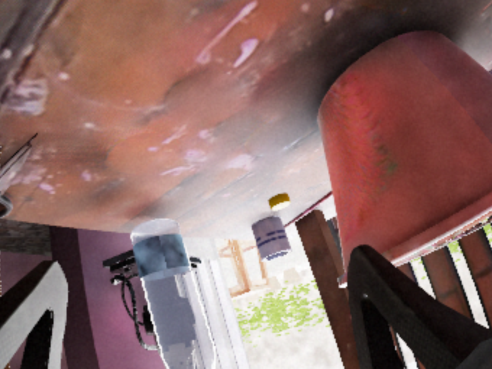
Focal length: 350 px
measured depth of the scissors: 26.0 centimetres
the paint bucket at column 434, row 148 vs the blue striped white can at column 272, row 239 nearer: the paint bucket
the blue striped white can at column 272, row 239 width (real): 5.2 centimetres
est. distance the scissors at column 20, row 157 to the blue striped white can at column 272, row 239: 41.8 centimetres
